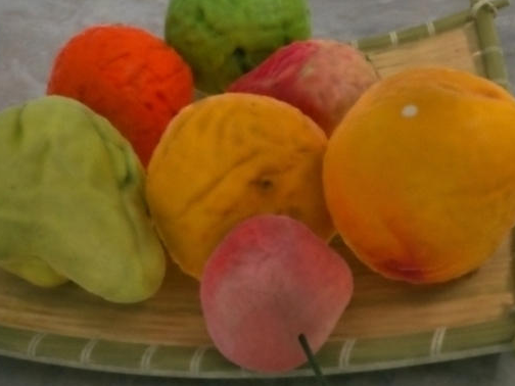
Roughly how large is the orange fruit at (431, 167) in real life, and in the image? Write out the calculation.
Actual span ≈ 6.7 cm
Endpoints: (362, 261), (495, 83)
Apparent span = sqrt((495 - 362)^2 + (261 - 83)^2) = 222 px
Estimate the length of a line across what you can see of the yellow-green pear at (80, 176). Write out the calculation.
Actual span ≈ 6.0 cm
Endpoints: (28, 280), (109, 121)
Apparent span = sqrt((109 - 28)^2 + (280 - 121)^2) = 178 px
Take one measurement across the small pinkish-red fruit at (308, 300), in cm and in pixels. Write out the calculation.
Actual span ≈ 3.8 cm
Endpoints: (266, 371), (337, 254)
Apparent span = sqrt((337 - 266)^2 + (371 - 254)^2) = 137 px
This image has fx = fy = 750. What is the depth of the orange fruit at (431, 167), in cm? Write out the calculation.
Distance = focal length * actual span / apparent span = 750 * 6.7 / 222 = 22.6 cm
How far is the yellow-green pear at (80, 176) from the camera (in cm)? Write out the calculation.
Distance = focal length * actual span / apparent span = 750 * 6.0 / 178 = 25.3 cm
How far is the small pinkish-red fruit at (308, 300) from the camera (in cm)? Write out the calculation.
Distance = focal length * actual span / apparent span = 750 * 3.8 / 137 = 20.8 cm
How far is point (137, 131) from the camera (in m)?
0.31
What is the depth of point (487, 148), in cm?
20.7
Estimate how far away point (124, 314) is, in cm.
25.4
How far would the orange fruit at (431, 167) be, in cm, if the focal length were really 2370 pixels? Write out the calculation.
Distance = focal length * actual span / apparent span = 2370 * 6.7 / 222 = 71.5 cm
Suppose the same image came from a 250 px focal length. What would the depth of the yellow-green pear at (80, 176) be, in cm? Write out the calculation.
Distance = focal length * actual span / apparent span = 250 * 6.0 / 178 = 8.4 cm
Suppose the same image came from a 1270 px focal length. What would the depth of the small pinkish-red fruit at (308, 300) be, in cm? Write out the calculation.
Distance = focal length * actual span / apparent span = 1270 * 3.8 / 137 = 35.2 cm
